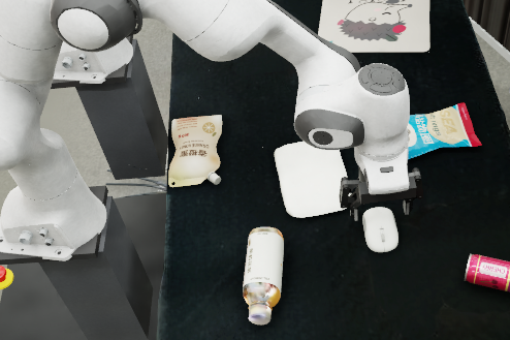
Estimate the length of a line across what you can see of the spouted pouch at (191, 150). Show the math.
True size ≈ 9.0 cm
Edges: (175, 149), (216, 152)
Size in the image = √((216 − 175)² + (152 − 149)²) = 41 px
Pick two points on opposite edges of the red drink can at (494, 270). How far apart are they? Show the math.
True size ≈ 4.9 cm
Edges: (490, 287), (497, 259)
Size in the image = √((497 − 490)² + (287 − 259)²) = 29 px
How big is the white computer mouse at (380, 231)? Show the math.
True size ≈ 8.9 cm
Edges: (377, 207), (384, 252)
Size in the image = √((384 − 377)² + (252 − 207)²) = 46 px
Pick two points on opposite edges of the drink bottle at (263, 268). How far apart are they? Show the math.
True size ≈ 6.8 cm
Edges: (244, 267), (282, 270)
Size in the image = √((282 − 244)² + (270 − 267)²) = 38 px
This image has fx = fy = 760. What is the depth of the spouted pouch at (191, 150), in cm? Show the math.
Depth = focal length × true size ÷ size in the image = 760 × 9.0 ÷ 41 = 166.8 cm
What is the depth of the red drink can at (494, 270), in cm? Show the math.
Depth = focal length × true size ÷ size in the image = 760 × 4.9 ÷ 29 = 128.4 cm
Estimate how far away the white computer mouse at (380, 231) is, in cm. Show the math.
Depth = focal length × true size ÷ size in the image = 760 × 8.9 ÷ 46 = 147.0 cm
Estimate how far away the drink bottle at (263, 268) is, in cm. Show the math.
Depth = focal length × true size ÷ size in the image = 760 × 6.8 ÷ 38 = 136.0 cm
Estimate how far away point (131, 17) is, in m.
1.01
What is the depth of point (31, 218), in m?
1.44
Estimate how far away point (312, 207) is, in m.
1.48
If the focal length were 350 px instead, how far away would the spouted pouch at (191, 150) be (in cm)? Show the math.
Depth = focal length × true size ÷ size in the image = 350 × 9.0 ÷ 41 = 76.8 cm
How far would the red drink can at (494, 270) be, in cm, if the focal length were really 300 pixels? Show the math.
Depth = focal length × true size ÷ size in the image = 300 × 4.9 ÷ 29 = 50.7 cm
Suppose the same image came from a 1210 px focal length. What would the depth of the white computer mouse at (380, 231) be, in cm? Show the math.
Depth = focal length × true size ÷ size in the image = 1210 × 8.9 ÷ 46 = 234.1 cm
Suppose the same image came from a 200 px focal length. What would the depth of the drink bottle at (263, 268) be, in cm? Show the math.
Depth = focal length × true size ÷ size in the image = 200 × 6.8 ÷ 38 = 35.8 cm
